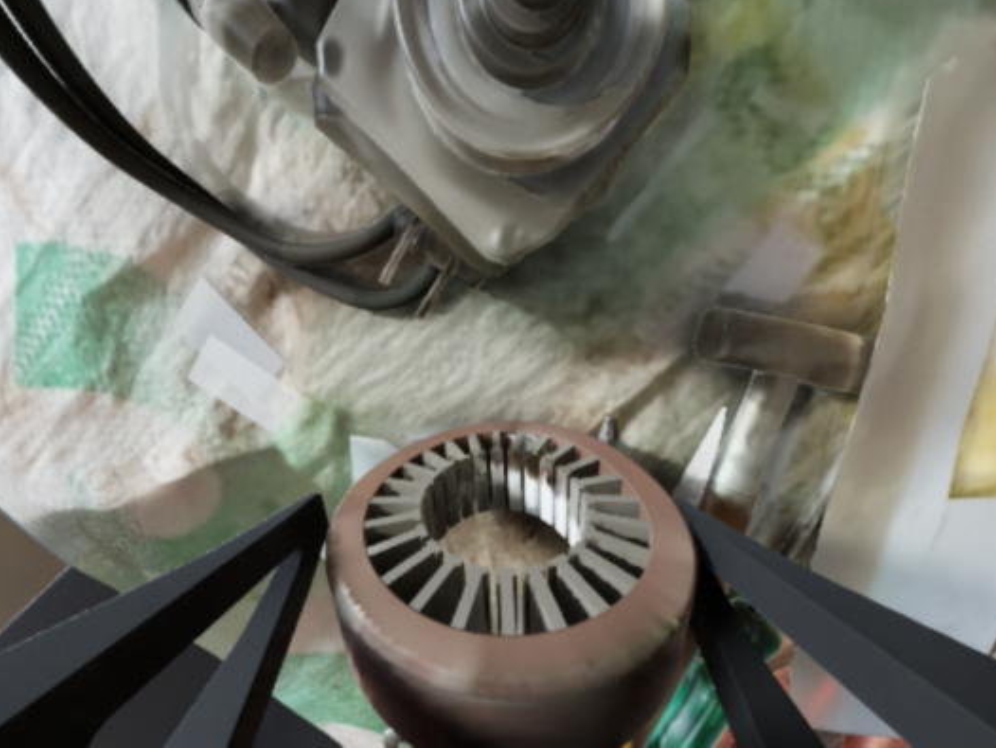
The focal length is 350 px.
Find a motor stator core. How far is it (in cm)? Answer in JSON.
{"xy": [409, 656], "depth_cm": 6.1}
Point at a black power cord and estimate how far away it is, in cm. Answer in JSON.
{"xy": [71, 99], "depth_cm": 9.1}
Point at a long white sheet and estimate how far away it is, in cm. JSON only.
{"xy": [924, 339], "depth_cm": 11.1}
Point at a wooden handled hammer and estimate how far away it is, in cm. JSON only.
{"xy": [820, 364], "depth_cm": 11.5}
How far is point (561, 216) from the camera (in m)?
0.066
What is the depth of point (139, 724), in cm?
27.9
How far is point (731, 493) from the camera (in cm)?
12.8
